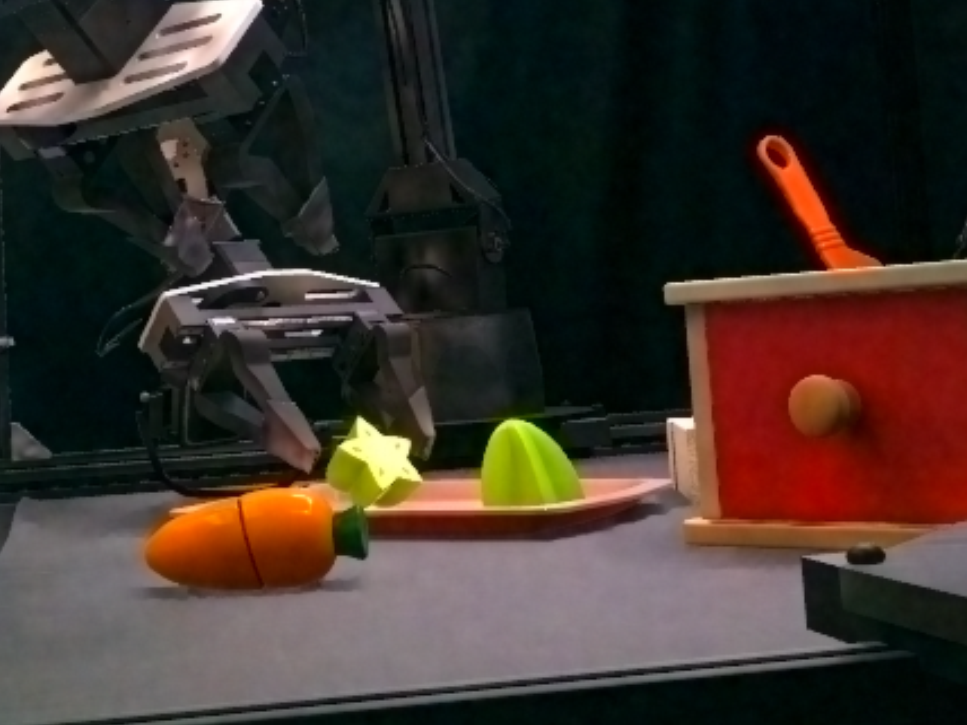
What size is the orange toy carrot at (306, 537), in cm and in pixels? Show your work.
Real size: about 4.5 cm
Opposite edges: (248, 537), (368, 537)
Size in the image = 368 - 248 = 120 px
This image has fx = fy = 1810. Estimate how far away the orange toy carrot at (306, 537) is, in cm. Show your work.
Distance from the camera = focal length * real size / size in the image = 1810 * 4.5 / 120 = 67.9 cm
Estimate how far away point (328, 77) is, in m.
1.532
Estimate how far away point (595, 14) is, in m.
1.499
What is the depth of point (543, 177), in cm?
148.2
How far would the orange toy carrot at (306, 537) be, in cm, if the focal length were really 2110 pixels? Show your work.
Distance from the camera = focal length * real size / size in the image = 2110 * 4.5 / 120 = 79.1 cm
